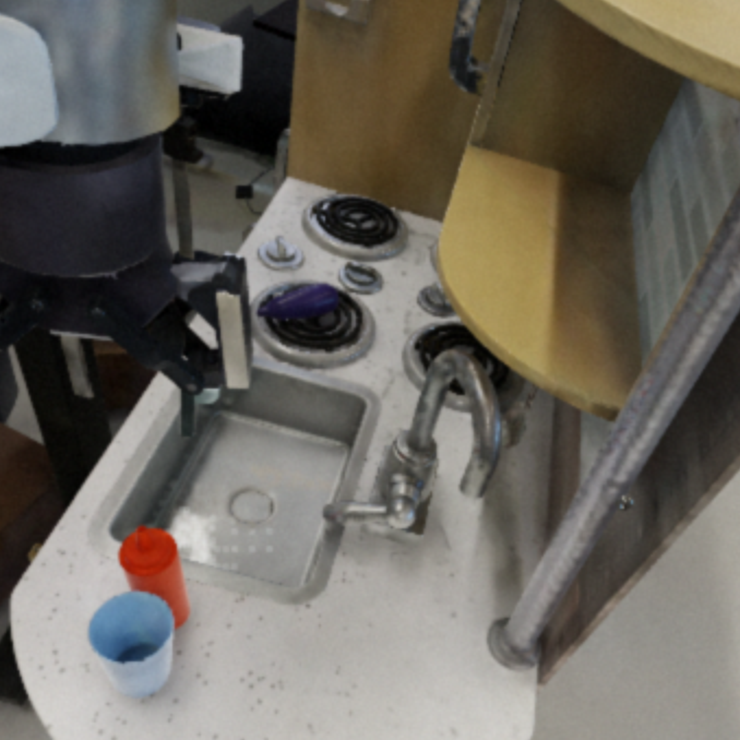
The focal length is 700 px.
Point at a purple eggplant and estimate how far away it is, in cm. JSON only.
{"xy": [306, 297], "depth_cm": 69.8}
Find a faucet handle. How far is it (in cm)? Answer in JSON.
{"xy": [396, 516], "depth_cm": 54.2}
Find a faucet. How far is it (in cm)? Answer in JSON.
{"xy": [428, 420], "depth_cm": 52.5}
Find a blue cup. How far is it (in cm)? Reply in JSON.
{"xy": [134, 636], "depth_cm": 47.2}
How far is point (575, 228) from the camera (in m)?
0.492
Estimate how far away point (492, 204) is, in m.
0.488
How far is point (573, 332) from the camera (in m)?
0.409
